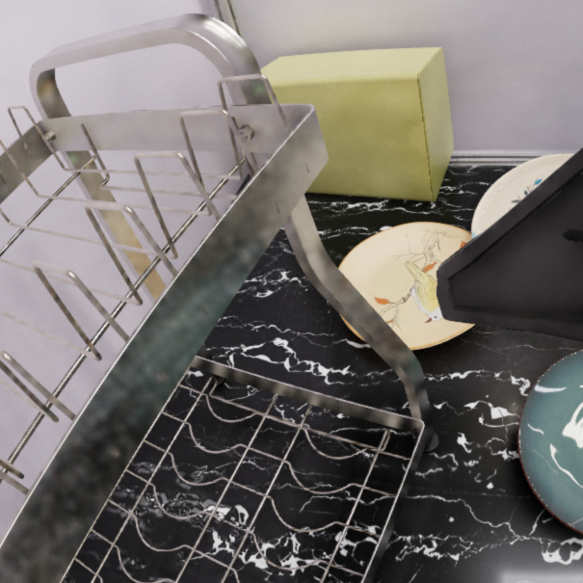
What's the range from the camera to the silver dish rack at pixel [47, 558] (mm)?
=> about 129 millimeters
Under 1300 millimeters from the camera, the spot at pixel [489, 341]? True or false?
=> true
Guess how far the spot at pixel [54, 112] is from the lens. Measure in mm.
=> about 342 millimeters
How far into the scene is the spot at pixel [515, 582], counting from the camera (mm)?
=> about 360 millimeters
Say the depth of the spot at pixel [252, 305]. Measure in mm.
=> about 672 millimeters
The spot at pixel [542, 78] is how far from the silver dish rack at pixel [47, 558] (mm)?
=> about 843 millimeters
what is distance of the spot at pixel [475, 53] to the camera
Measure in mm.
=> about 696 millimeters
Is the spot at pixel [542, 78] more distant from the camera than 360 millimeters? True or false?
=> true
